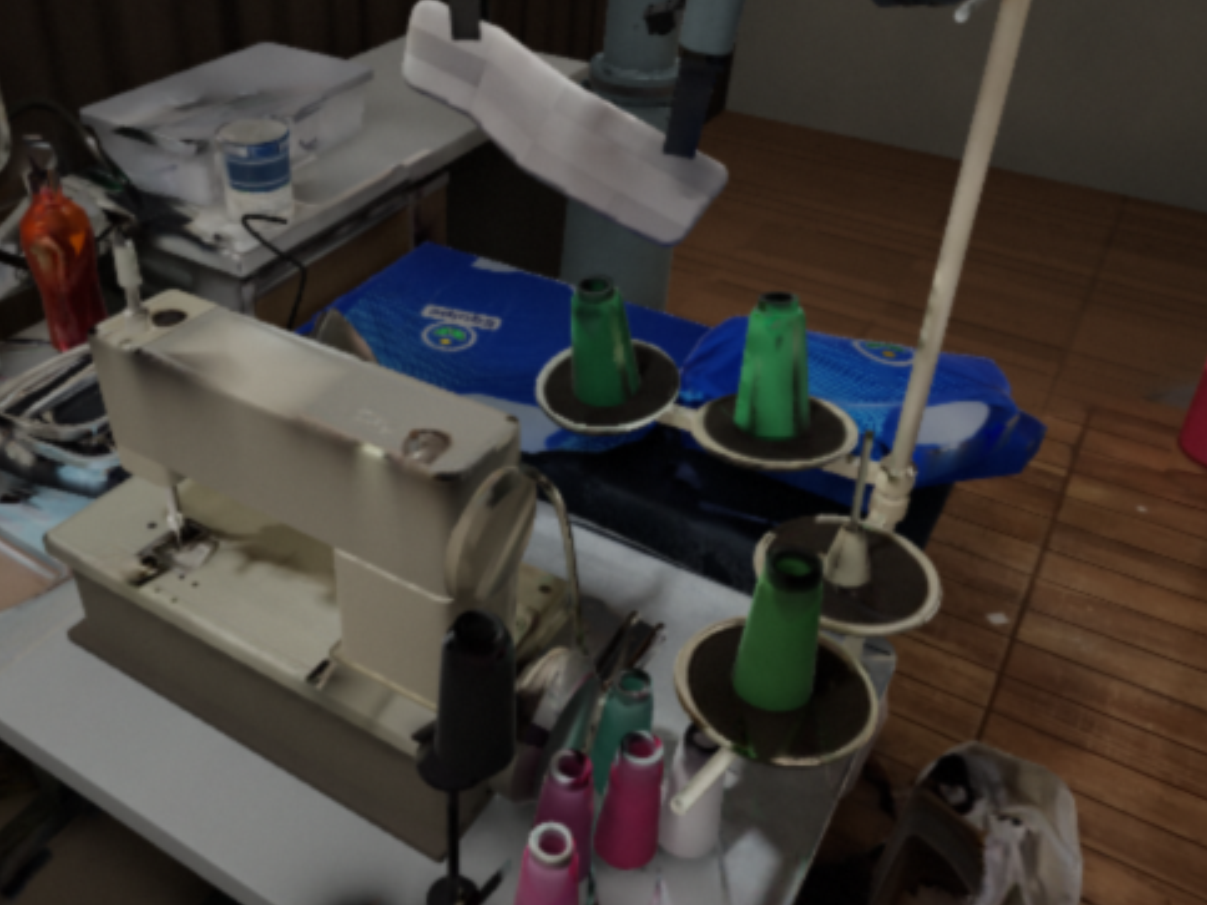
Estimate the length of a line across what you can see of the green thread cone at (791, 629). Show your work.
Physical size ≈ 3.9 cm
Edge pixels: (746, 622), (817, 633)
Size in the image = √((817 − 746)² + (633 − 622)²) = 72 px
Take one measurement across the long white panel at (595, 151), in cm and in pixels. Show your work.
Physical size ≈ 34.2 cm
Edge pixels: (406, 35), (702, 216)
Size in the image = √((702 − 406)² + (216 − 35)²) = 347 px
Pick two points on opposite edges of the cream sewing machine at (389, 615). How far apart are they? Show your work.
Physical size ≈ 39.7 cm
Edge pixels: (114, 441), (585, 739)
Size in the image = √((585 − 114)² + (739 − 441)²) = 557 px
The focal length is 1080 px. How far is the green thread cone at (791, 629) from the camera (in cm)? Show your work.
Depth = focal length × physical size / size in the image = 1080 × 3.9 / 72 = 58.5 cm
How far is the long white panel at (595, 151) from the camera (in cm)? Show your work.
Depth = focal length × physical size / size in the image = 1080 × 34.2 / 347 = 106.4 cm
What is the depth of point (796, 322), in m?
0.76
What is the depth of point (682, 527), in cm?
98.1
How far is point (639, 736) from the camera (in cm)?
71.1
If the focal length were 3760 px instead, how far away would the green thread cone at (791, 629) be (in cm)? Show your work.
Depth = focal length × physical size / size in the image = 3760 × 3.9 / 72 = 203.7 cm
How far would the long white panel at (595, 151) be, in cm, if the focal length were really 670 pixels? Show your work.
Depth = focal length × physical size / size in the image = 670 × 34.2 / 347 = 66.0 cm
